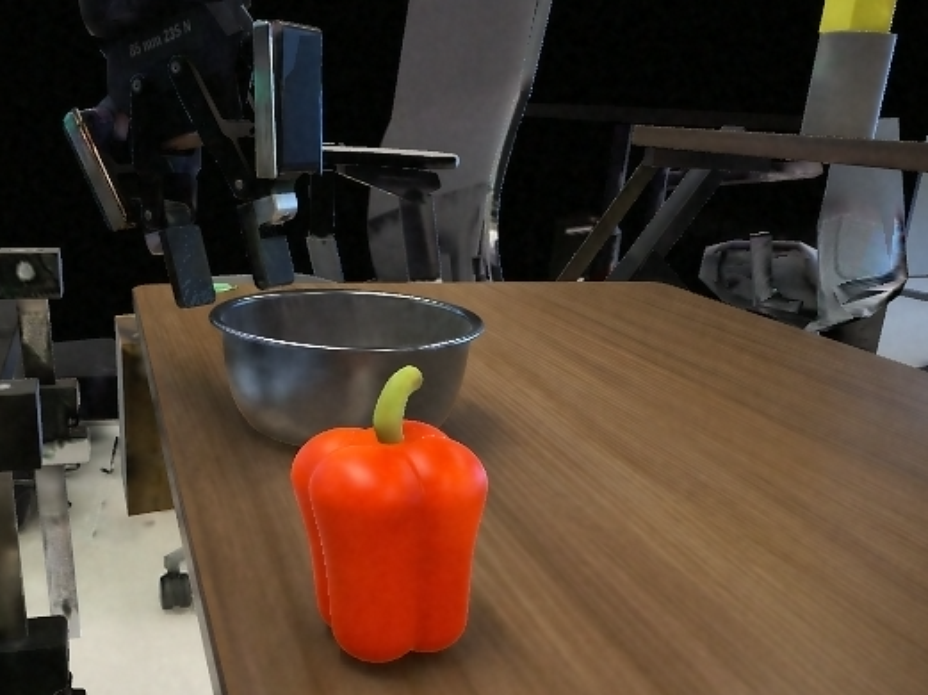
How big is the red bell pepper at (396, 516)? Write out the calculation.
Physical span ≈ 6.3 cm
Endpoints: (374, 409), (425, 652)
Apparent span = √((425 − 374)² + (652 − 409)²) = 248 px
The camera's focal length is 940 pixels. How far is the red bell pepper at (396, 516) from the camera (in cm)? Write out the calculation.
Distance from the camera = focal length × physical span / apparent span = 940 × 6.3 / 248 = 23.9 cm
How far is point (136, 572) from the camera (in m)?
1.739
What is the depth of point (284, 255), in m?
0.423
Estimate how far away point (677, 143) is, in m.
0.705
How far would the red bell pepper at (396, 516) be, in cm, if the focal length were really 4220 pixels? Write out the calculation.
Distance from the camera = focal length × physical span / apparent span = 4220 × 6.3 / 248 = 107.2 cm
